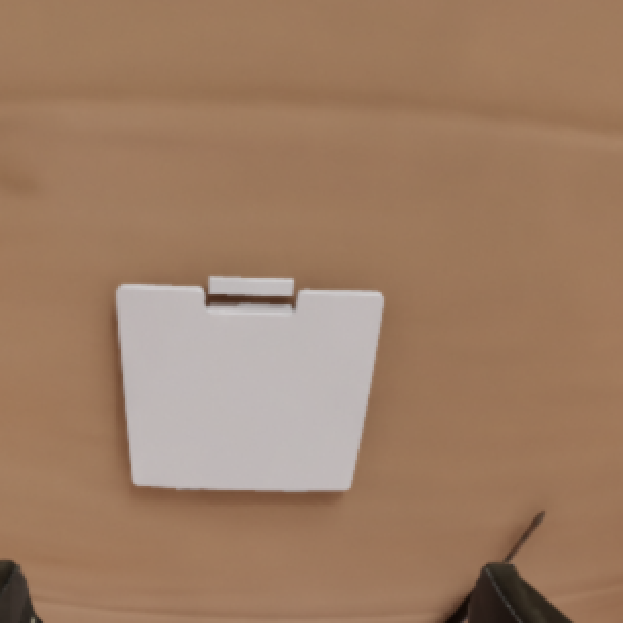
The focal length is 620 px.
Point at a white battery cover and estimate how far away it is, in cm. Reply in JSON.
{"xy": [266, 366], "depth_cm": 14.2}
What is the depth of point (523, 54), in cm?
11.4
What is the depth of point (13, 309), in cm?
14.0
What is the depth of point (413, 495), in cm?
16.4
